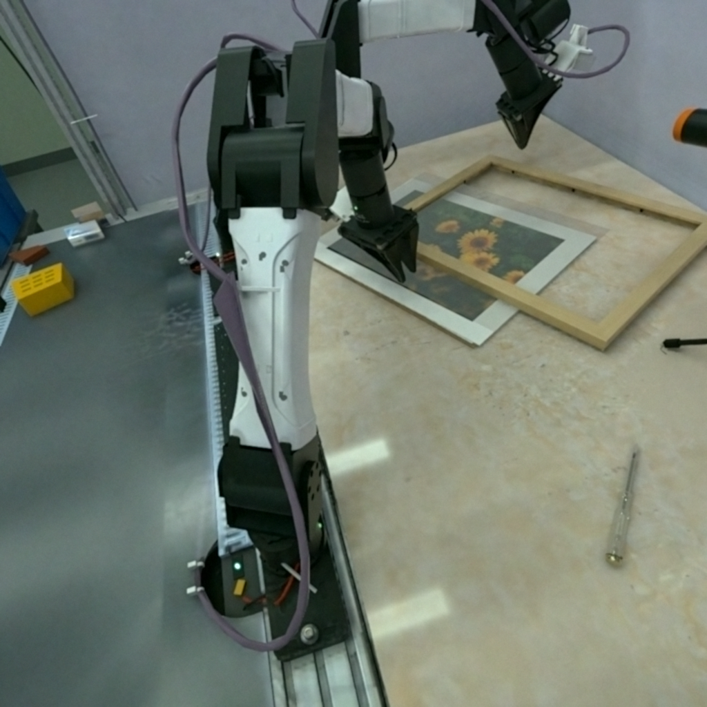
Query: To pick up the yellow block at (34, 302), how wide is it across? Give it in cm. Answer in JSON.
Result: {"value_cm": 10.7}
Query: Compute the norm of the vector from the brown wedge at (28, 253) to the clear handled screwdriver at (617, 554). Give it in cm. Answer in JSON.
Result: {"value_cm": 116.6}
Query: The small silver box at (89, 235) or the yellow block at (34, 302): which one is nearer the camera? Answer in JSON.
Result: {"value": "yellow block"}
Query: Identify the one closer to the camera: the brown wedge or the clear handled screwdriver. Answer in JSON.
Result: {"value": "clear handled screwdriver"}
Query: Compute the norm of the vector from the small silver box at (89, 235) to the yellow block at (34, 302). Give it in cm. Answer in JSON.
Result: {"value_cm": 22.6}
